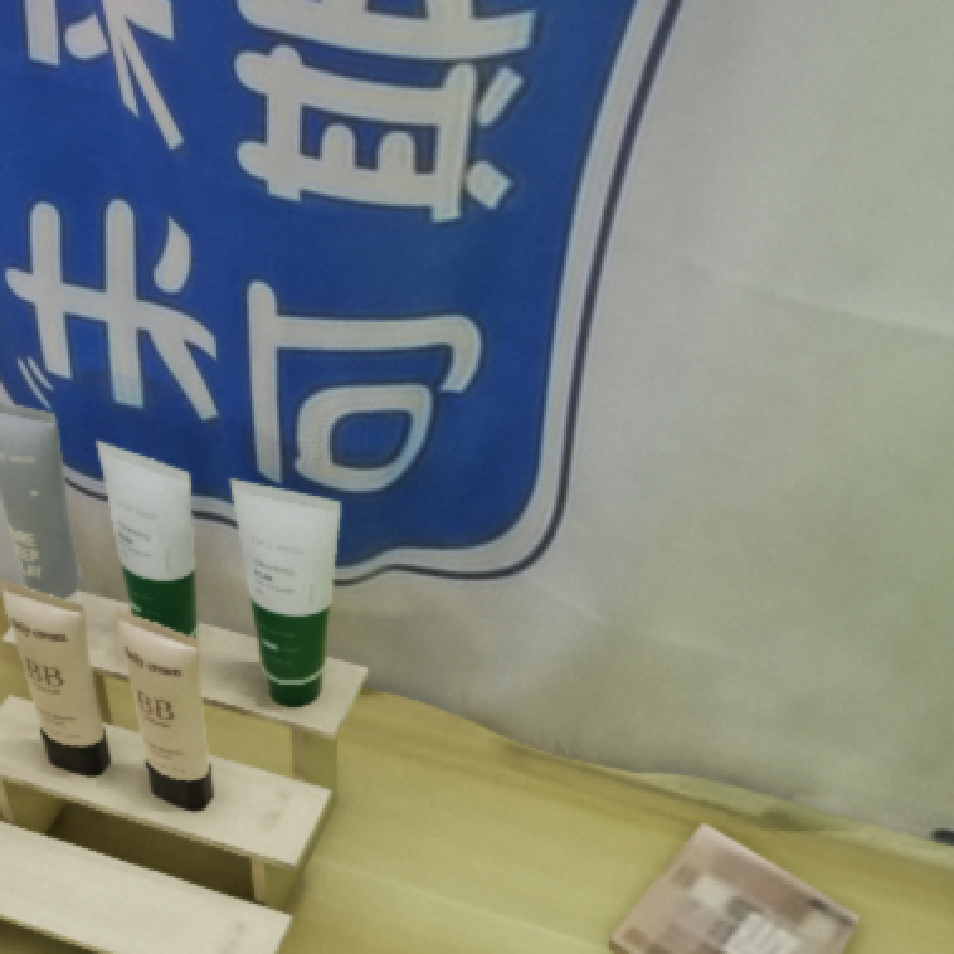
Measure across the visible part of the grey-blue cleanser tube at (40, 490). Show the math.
Actual span ≈ 3.3 cm
Opposite edges: (0, 501), (65, 485)
Apparent span = √((65 - 0)² + (501 - 485)²) = 67 px
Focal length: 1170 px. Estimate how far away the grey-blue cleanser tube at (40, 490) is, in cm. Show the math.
Distance = focal length · actual span / apparent span = 1170 · 3.3 / 67 = 57.6 cm
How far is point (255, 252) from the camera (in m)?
0.543
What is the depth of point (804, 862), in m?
0.675
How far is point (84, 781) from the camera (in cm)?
60.8
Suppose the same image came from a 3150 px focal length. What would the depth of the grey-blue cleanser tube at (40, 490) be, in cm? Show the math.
Distance = focal length · actual span / apparent span = 3150 · 3.3 / 67 = 155.1 cm
